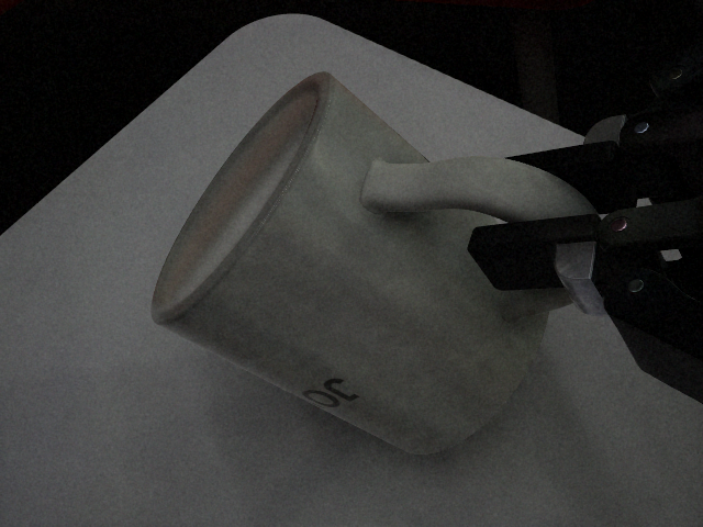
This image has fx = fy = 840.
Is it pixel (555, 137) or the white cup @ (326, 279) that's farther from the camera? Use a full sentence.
Between pixel (555, 137) and the white cup @ (326, 279), the object deeper in the scene is pixel (555, 137).
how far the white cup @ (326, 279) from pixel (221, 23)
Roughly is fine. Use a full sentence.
The estimated distance from pixel (221, 23) to the white cup @ (326, 279) is 137 cm.
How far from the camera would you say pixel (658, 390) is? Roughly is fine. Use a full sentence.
The z-distance from the camera to pixel (658, 390) is 33 cm.
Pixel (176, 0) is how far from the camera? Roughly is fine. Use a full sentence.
Pixel (176, 0) sits 158 cm from the camera.
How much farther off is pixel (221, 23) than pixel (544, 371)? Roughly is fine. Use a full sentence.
With pixel (544, 371) set to zero depth, pixel (221, 23) sits at 119 cm.
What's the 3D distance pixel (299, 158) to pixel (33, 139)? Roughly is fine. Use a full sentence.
distance from pixel (299, 158) to pixel (33, 139) is roughly 130 cm
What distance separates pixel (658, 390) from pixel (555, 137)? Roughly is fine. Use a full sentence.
A straight line from pixel (658, 390) to pixel (555, 137) would be 14 cm long.
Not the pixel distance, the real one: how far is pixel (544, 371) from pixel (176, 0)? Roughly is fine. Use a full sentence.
The estimated distance from pixel (176, 0) to pixel (544, 371) is 141 cm.
